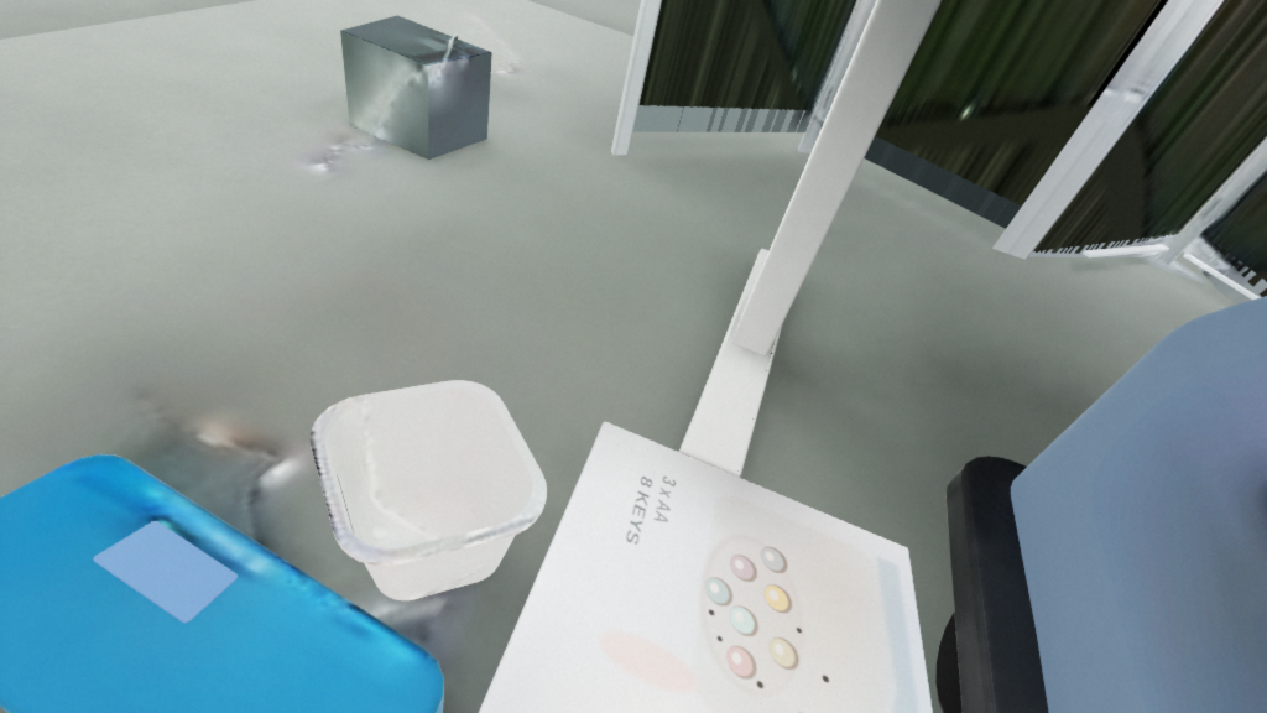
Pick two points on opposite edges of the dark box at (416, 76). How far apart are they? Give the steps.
Physical size ~ 22.0 cm
Edges: (390, 143), (435, 29)
Apparent size = sqrt((435 - 390)**2 + (143 - 29)**2) = 123 px
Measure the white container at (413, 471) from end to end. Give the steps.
Physical size ~ 14.9 cm
Edges: (328, 512), (534, 458)
Apparent size = sqrt((534 - 328)**2 + (512 - 458)**2) = 213 px
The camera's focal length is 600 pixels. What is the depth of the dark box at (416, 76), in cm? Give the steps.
Distance = focal length * physical size / apparent size = 600 * 22.0 / 123 = 107.3 cm
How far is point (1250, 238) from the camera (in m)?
1.336
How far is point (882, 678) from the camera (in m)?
0.349
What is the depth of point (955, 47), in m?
1.214
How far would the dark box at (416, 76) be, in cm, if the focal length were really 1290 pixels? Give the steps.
Distance = focal length * physical size / apparent size = 1290 * 22.0 / 123 = 230.7 cm
